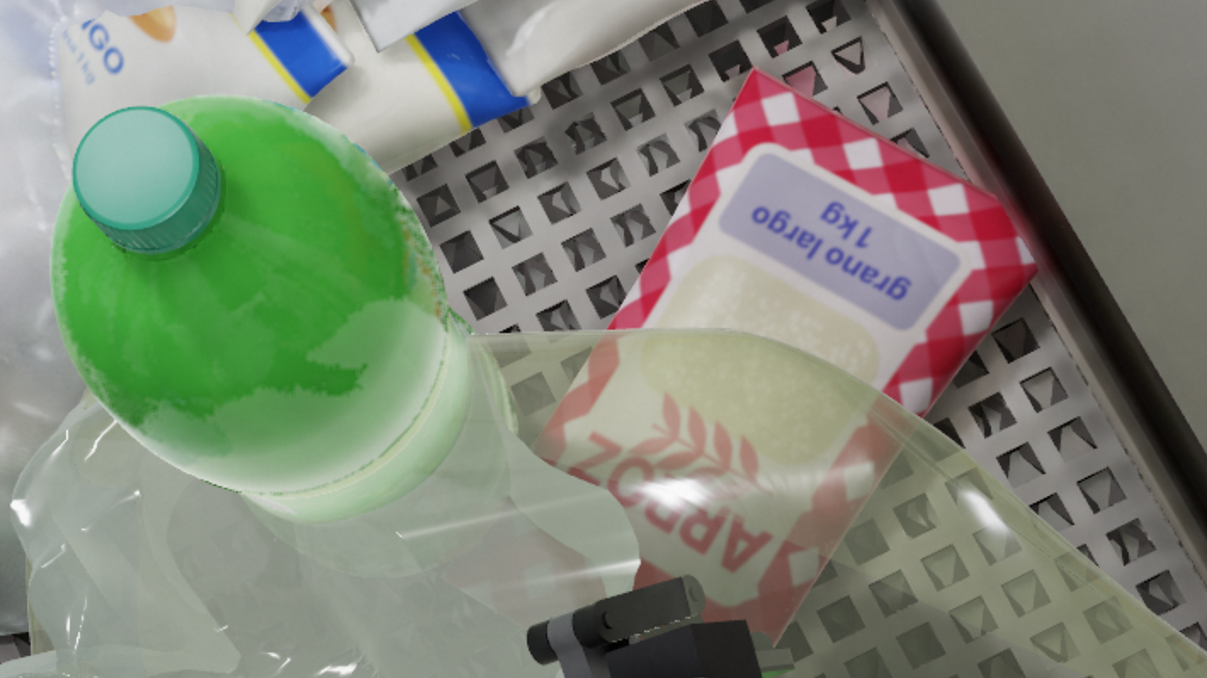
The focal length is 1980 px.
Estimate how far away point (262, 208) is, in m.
0.477
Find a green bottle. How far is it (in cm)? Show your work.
Position in the image: (279, 316)
Edges: (124, 429), (398, 188)
Apparent size = sqrt((398 - 124)**2 + (429 - 188)**2) = 365 px
Real size ~ 9.6 cm
Distance = focal length * real size / apparent size = 1980 * 9.6 / 365 = 52.1 cm
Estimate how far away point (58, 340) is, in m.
0.750
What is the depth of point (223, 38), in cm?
72.5
